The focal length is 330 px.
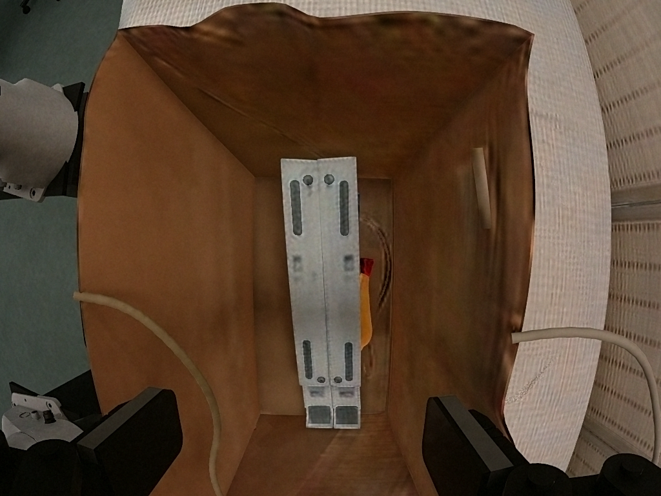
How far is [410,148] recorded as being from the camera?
234mm

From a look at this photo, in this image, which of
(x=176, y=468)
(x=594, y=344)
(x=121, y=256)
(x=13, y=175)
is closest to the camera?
(x=121, y=256)

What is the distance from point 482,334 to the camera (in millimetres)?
108

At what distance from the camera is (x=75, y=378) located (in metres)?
0.477

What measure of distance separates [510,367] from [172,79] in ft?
0.577

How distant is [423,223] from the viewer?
0.216 m

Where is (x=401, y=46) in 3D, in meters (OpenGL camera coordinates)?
(0.026, 0.074, -0.103)

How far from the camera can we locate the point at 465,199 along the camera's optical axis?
13.9 centimetres

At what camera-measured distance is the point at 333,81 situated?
0.426 feet

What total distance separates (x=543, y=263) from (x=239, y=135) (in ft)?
1.198

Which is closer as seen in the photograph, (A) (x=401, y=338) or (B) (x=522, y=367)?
(A) (x=401, y=338)

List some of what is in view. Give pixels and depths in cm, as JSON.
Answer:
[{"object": "silver folding laptop stand", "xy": [336, 331], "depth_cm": 28.9}]

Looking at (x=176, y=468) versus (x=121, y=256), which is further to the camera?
(x=176, y=468)

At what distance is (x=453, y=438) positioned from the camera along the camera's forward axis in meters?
0.060

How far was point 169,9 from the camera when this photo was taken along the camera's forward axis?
33.9 centimetres

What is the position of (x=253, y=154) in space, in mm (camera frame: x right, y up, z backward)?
(-64, 77, -258)

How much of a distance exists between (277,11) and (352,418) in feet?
1.154

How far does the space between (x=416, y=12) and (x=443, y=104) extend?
0.077 m
